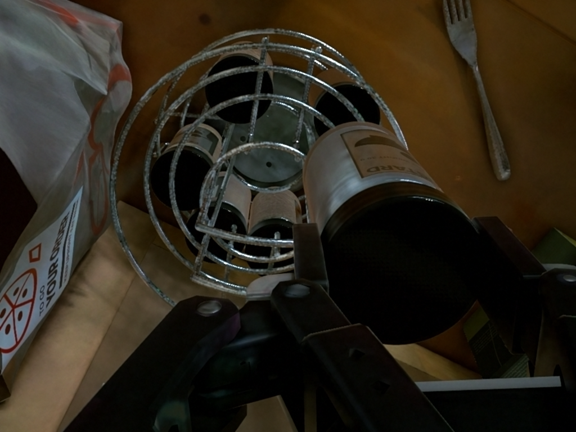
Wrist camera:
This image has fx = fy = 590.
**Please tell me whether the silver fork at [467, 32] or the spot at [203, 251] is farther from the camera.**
The silver fork at [467, 32]

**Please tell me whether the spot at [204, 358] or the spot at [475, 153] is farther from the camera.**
The spot at [475, 153]

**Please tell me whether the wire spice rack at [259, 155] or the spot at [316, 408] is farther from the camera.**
The wire spice rack at [259, 155]

